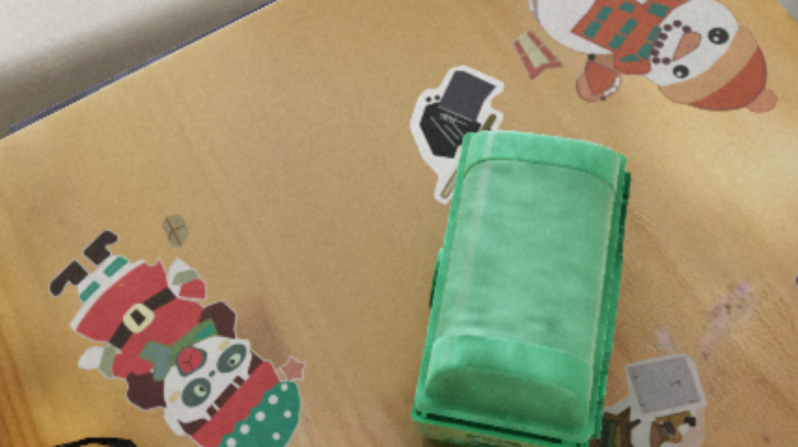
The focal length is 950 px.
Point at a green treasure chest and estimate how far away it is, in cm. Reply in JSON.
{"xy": [550, 336], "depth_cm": 38.6}
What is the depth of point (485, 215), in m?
0.41
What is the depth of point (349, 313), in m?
0.51
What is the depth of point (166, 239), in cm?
53.4
